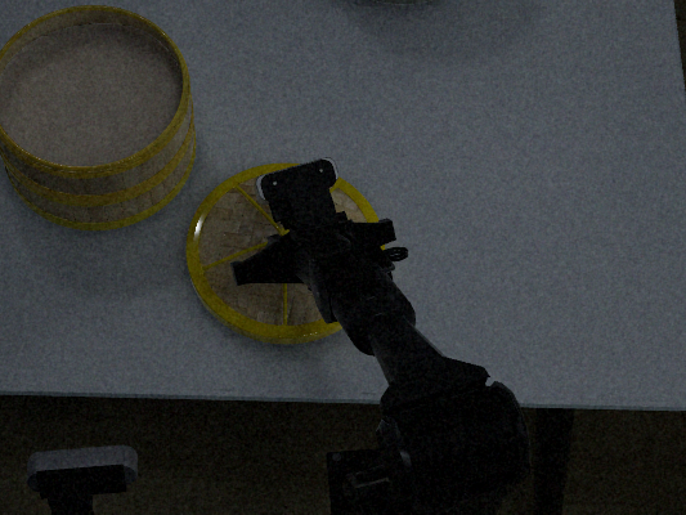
point (x=411, y=309) or the bamboo steamer basket at (x=117, y=175) nearer to camera
Use a full sentence. Between point (x=411, y=309) and the bamboo steamer basket at (x=117, y=175), the one more in the foreground is point (x=411, y=309).
Give the depth of point (x=225, y=201) relative to the camera. Tell me briefly. Point (x=225, y=201) is at a depth of 1.50 meters.
Distance of the bamboo steamer basket at (x=117, y=175) relative to point (x=225, y=201)? Use a full sentence. The estimated distance from the bamboo steamer basket at (x=117, y=175) to point (x=225, y=201) is 0.14 meters.
Has point (x=135, y=106) got more than 3 meters of space between it and the camera? no
